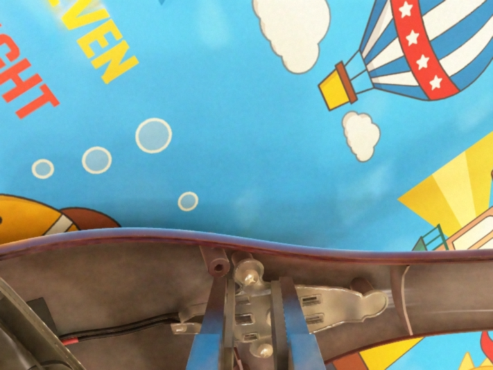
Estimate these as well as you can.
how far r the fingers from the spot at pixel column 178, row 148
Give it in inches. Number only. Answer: 2.4
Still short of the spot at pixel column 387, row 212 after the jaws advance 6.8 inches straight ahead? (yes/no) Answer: No
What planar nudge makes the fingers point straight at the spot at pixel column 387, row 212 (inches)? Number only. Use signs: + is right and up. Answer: (2.4, 0.2)
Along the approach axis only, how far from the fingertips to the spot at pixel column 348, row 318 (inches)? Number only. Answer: 0.3
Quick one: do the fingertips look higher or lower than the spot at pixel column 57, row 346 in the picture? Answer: Higher
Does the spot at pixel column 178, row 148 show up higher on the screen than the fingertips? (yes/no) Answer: Yes
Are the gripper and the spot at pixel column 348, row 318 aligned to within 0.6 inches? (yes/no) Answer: No
